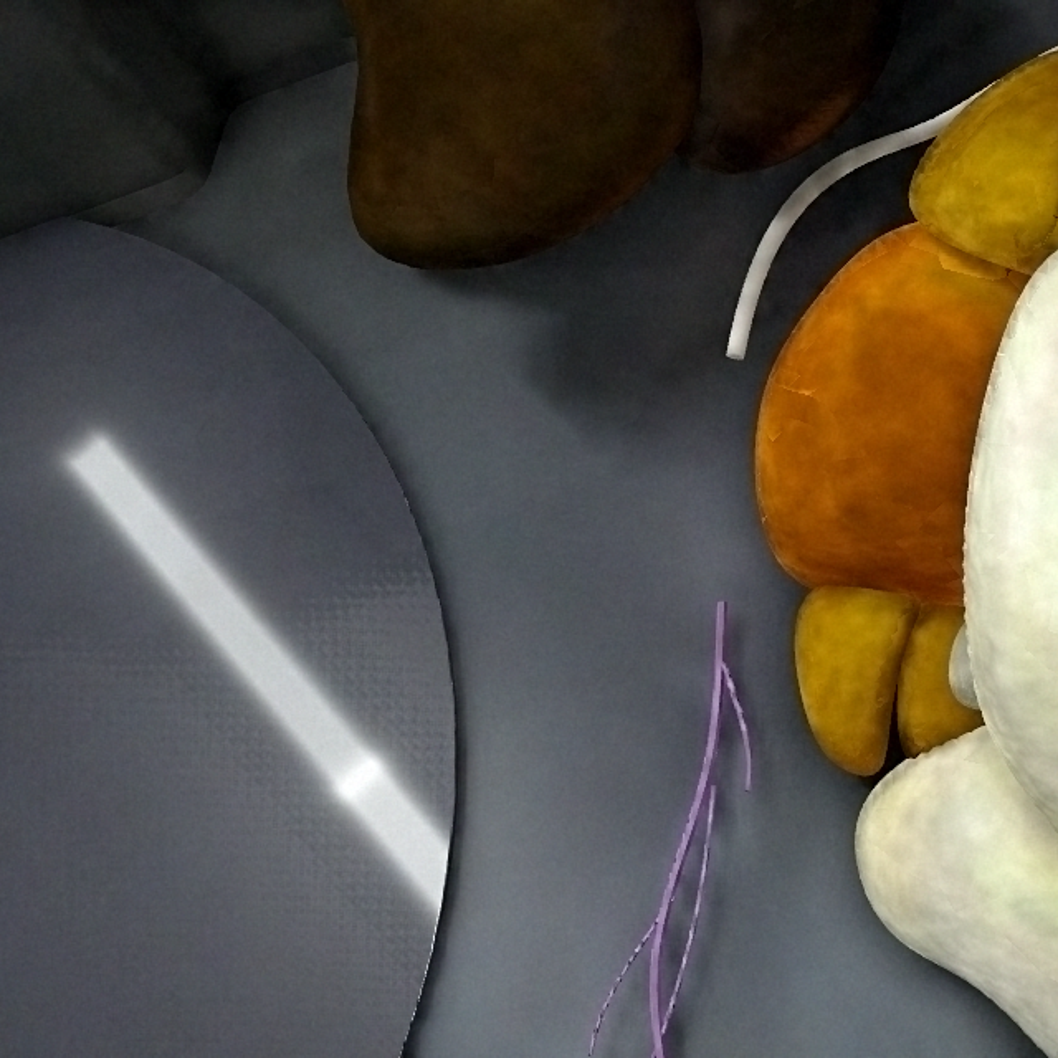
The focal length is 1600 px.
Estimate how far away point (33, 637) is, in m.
0.173
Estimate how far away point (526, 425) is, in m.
0.172
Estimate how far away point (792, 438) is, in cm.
13.8
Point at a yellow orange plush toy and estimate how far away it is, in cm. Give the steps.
Position in the image: (872, 556)
Endpoints: (796, 662), (1057, 46)
Apparent span = sqrt((1057 - 796)^2 + (662 - 46)^2) = 669 px
Actual span ≈ 5.7 cm
Distance = focal length * actual span / apparent span = 1600 * 5.7 / 669 = 13.6 cm
